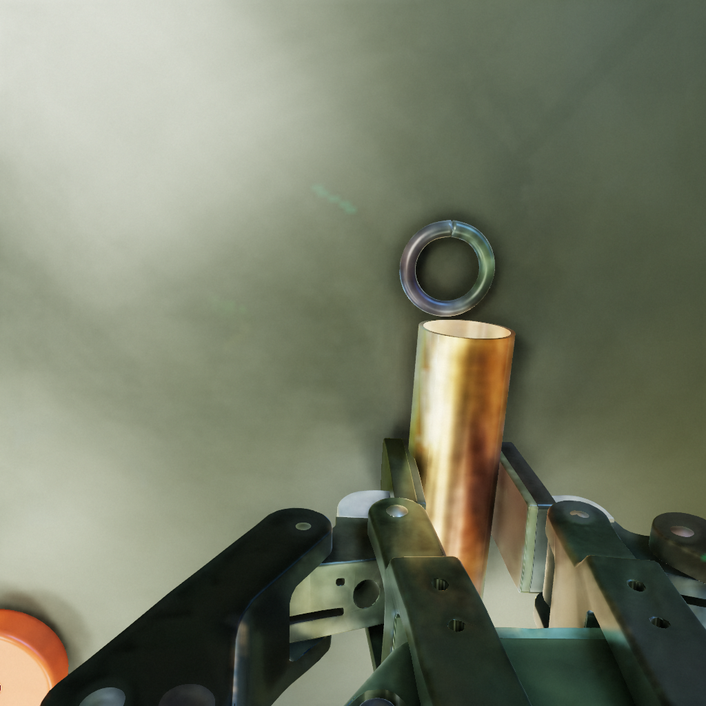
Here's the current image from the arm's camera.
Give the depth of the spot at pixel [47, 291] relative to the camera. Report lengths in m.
0.158 meters.
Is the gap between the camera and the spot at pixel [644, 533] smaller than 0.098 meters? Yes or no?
No.
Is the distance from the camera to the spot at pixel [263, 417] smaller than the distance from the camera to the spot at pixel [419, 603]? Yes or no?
No.
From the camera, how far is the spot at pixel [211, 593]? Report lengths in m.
0.095 meters.
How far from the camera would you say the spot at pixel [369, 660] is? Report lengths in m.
0.188 meters.
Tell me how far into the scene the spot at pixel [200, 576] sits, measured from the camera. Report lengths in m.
0.100 meters.
